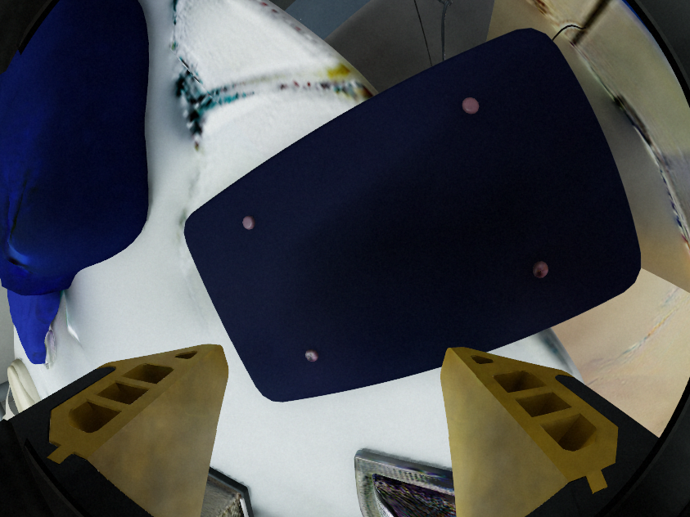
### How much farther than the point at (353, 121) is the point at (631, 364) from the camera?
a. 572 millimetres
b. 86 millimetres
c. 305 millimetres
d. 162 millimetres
a

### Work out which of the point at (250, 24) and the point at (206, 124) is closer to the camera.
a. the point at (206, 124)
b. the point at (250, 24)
b

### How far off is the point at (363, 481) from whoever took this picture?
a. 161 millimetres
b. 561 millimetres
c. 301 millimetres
a

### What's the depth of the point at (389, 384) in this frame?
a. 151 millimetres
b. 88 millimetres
a

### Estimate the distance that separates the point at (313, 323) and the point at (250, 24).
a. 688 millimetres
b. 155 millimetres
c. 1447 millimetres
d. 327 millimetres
b

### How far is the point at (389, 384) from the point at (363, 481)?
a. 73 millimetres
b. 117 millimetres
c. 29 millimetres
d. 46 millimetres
a

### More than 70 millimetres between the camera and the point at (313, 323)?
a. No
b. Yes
b

